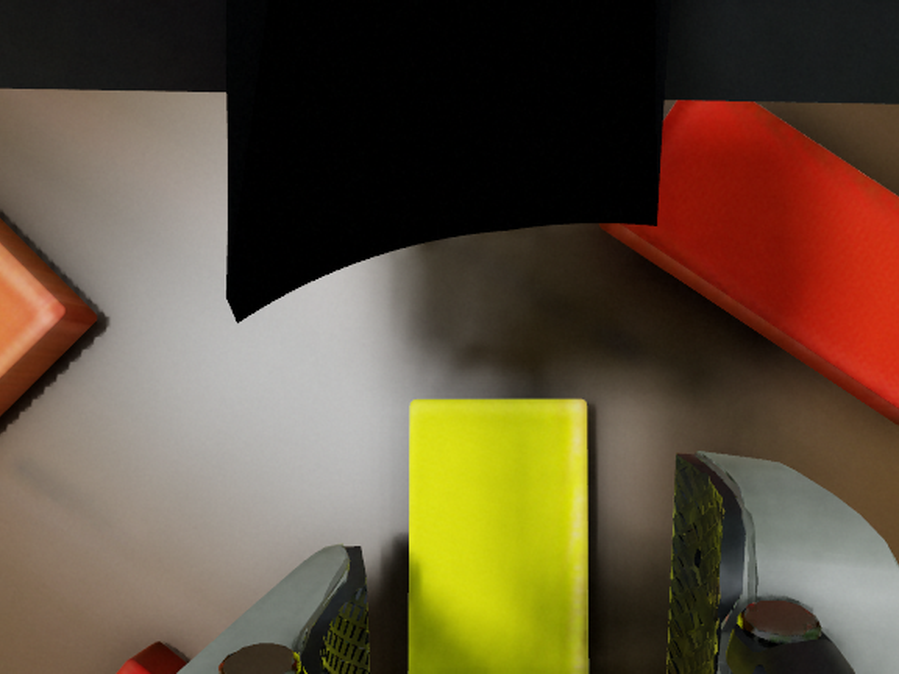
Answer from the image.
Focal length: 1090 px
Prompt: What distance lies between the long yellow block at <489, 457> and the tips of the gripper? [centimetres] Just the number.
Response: 2.0

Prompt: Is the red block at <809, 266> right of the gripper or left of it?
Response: right

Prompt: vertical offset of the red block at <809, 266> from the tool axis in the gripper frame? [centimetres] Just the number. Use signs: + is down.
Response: -4.2

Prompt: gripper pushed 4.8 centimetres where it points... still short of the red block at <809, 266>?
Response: No.

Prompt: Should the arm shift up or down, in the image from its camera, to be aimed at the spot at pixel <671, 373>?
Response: up

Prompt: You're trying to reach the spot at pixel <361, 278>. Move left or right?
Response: left

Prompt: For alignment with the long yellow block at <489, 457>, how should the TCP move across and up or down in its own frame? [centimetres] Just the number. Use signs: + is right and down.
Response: (-0.5, -1.4)

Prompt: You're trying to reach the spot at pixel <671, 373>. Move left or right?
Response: right

